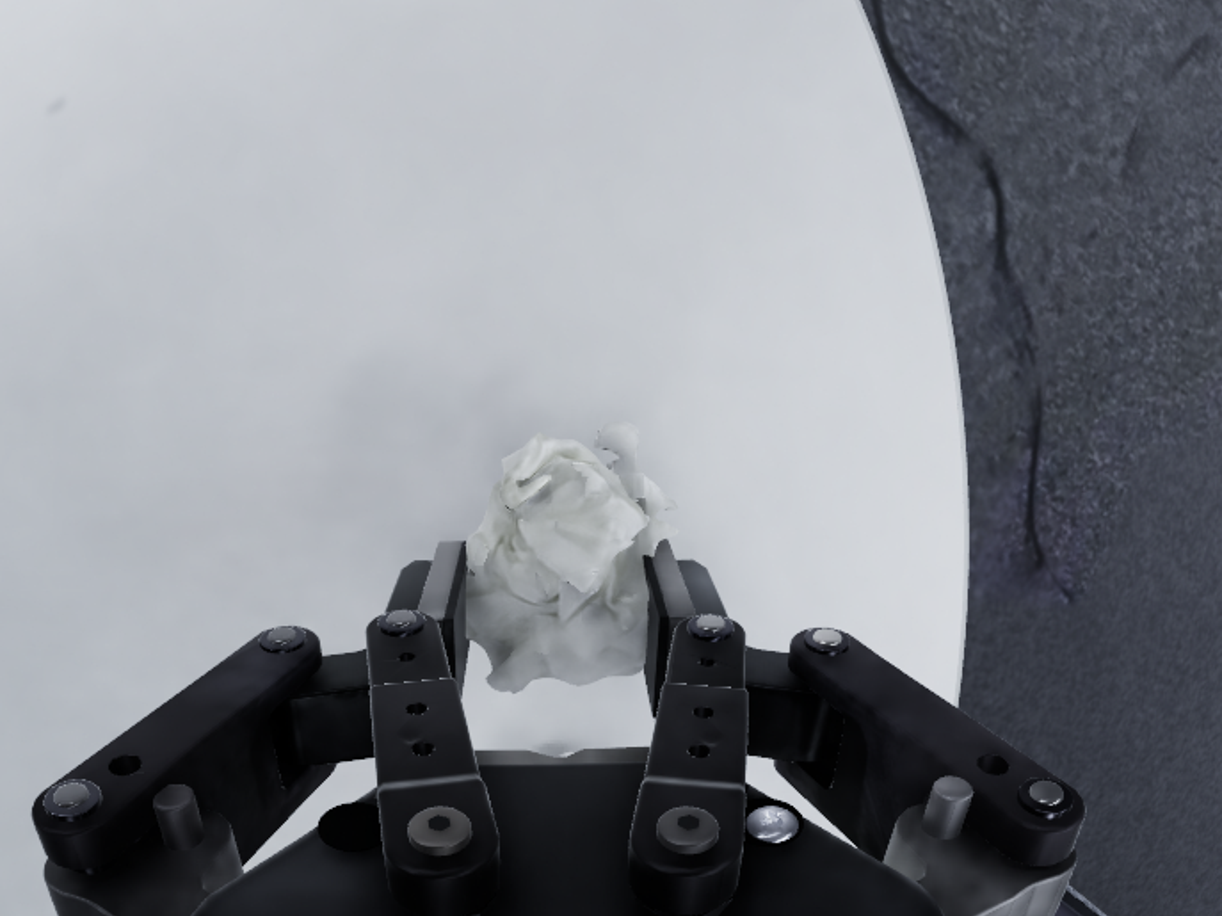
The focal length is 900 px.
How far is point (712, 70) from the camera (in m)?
0.22
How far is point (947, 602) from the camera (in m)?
0.22
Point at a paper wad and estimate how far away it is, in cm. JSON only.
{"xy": [561, 571], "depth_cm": 15.6}
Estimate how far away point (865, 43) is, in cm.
21.7
